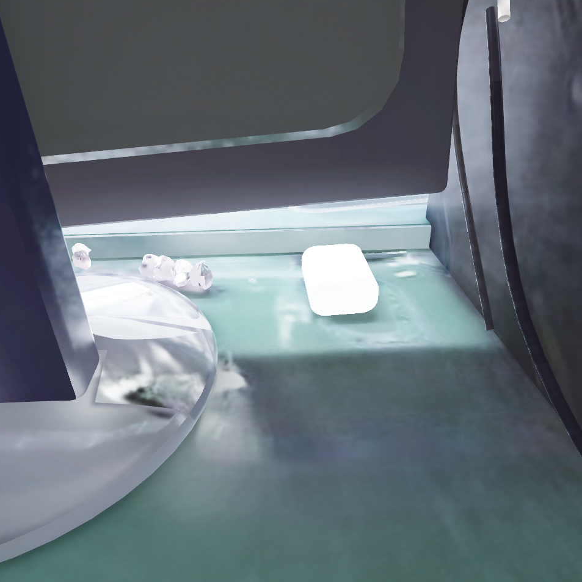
Input: Estimate the distance between the camera and the small white lumps at (158, 267). Use centimeters.
Output: approximately 31.4 centimetres
Input: From the camera, how far is the white power adapter at (345, 273)? Use centimeters.
Output: approximately 28.1 centimetres
Input: What's the camera depth reading for the point at (559, 167)? Use centimeters.
Output: approximately 20.0 centimetres
